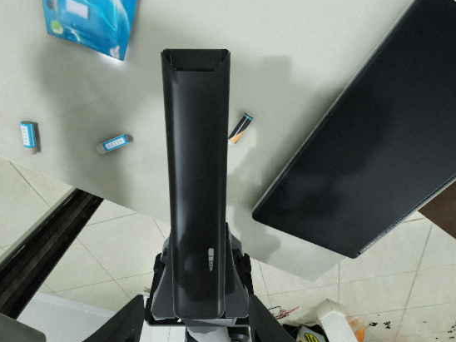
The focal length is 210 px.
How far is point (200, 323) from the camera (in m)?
0.183
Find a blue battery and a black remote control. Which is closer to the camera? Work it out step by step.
Blue battery: pixel (113, 142), depth ~ 30.3 cm
Black remote control: pixel (182, 59), depth ~ 10.0 cm
Depths: 10.0 < 30.3
Answer: black remote control
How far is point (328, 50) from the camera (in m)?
0.256
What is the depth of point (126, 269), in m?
1.742
